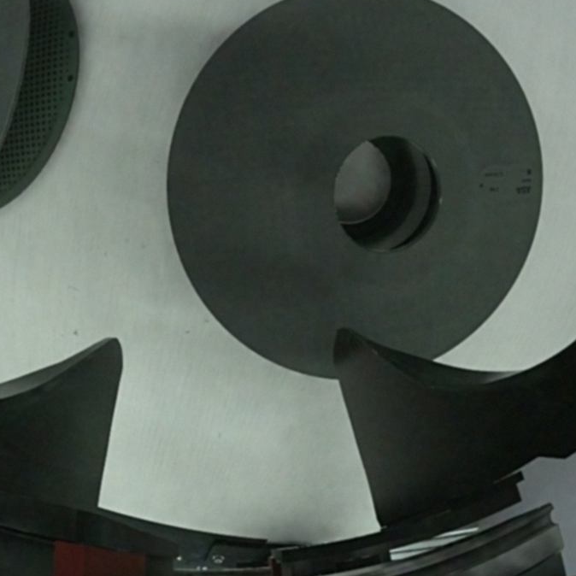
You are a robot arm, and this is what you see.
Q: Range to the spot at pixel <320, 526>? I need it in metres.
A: 0.362
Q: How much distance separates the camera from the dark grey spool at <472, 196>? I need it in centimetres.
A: 16.4
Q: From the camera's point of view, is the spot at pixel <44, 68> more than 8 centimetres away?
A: yes
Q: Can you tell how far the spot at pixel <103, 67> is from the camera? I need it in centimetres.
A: 17.3
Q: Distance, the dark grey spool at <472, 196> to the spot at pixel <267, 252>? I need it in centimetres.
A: 10.6
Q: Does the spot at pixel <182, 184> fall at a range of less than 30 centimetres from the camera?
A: yes
